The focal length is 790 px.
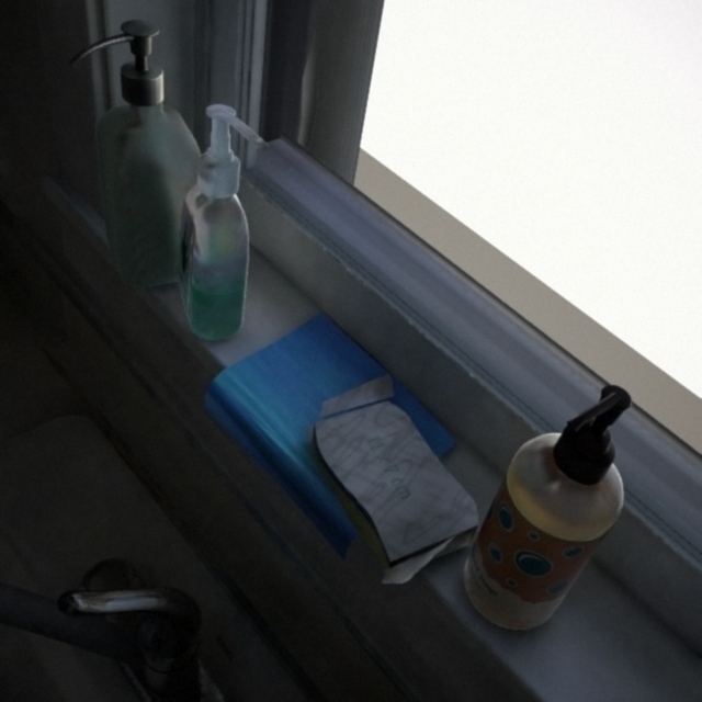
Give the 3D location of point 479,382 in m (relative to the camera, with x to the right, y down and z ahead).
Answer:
(0.088, 0.021, 0.535)

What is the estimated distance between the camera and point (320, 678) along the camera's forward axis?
0.699 metres

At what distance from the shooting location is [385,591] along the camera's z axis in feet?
1.815

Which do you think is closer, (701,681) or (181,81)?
(701,681)

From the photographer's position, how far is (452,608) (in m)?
0.477

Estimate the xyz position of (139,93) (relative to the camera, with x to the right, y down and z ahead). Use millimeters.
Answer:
(-144, -176, 537)

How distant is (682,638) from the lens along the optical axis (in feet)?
1.581

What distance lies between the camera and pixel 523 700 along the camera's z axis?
45.4cm

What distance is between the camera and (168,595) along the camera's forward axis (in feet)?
1.884

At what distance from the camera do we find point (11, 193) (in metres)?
0.935

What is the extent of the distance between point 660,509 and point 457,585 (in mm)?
132

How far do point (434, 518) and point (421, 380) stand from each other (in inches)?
4.95

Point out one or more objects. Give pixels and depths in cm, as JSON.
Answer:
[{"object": "clear soap bottle", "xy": [213, 248], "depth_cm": 55.0}, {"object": "faucet fixture", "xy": [159, 622], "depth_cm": 56.9}]

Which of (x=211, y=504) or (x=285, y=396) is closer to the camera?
(x=285, y=396)

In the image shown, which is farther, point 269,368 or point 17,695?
point 17,695

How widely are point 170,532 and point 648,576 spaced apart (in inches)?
18.09

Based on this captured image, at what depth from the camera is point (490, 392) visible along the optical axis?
0.530m

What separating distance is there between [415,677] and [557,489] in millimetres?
295
